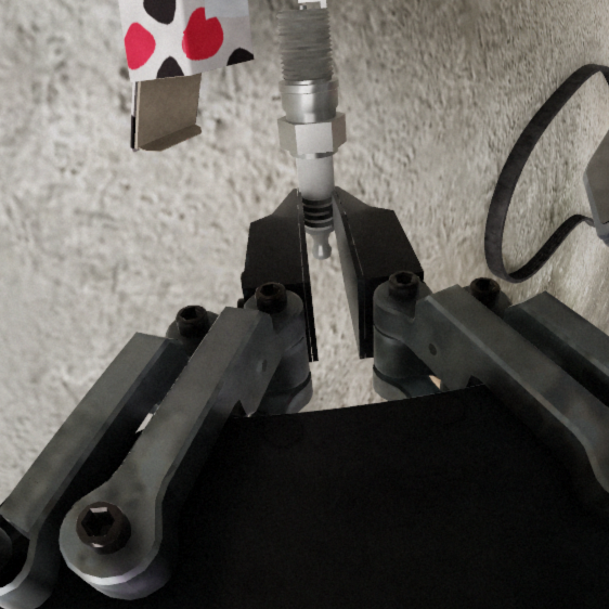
In this image, pixel x=586, y=3 is behind the spark plug at x=311, y=79 by roughly 23.4 cm.
The picture puts pixel x=525, y=134 at a depth of 32.7 cm.
The distance from the camera to pixel x=603, y=131 comes out to 48.3 cm.
The vector from the spark plug at x=311, y=79 to pixel x=240, y=28 has a length of 2.8 cm.
As the crow flies, pixel x=586, y=3 to pixel x=266, y=93 is 42.3 cm.
Along the camera's viewing axis, pixel x=240, y=28 is 10.4 cm out.
Pixel x=322, y=165 lies at roughly 11.6 cm from the camera.
